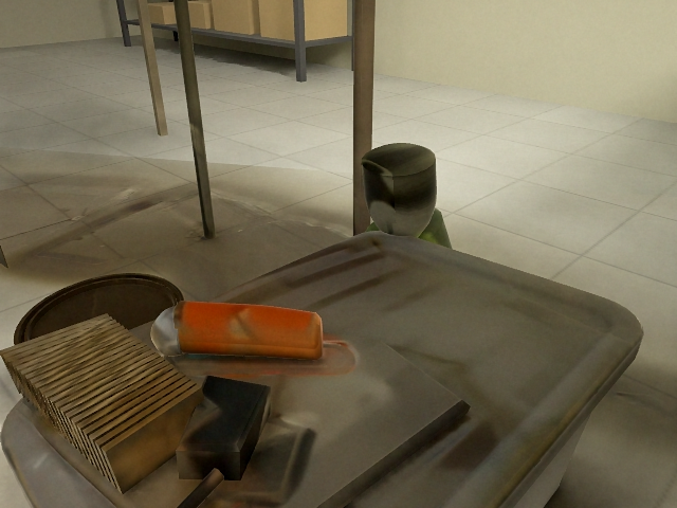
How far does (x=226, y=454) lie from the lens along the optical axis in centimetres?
32.4

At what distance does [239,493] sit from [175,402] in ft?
0.22

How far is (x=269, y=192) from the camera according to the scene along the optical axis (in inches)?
54.14

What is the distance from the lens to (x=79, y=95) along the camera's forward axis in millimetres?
2389

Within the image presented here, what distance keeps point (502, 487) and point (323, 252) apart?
33.8 cm

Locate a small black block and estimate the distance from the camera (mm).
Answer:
(226, 437), 329 mm

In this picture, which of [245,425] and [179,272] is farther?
[179,272]

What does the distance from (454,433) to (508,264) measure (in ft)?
2.33

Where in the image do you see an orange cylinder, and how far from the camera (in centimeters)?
[262,329], 41.7 centimeters

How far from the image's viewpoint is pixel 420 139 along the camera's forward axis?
69.94 inches

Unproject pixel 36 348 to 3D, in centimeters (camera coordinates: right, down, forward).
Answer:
(-21.6, 6.8, 38.8)

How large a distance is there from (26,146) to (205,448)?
5.706 ft

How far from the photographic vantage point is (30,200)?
1.33 metres

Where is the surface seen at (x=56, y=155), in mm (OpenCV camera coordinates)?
(-860, -302, 1651)

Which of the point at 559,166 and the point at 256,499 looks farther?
the point at 559,166

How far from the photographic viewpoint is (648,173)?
1.48 metres

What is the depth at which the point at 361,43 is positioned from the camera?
0.71 m

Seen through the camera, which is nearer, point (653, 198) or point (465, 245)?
point (465, 245)

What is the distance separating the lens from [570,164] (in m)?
1.55
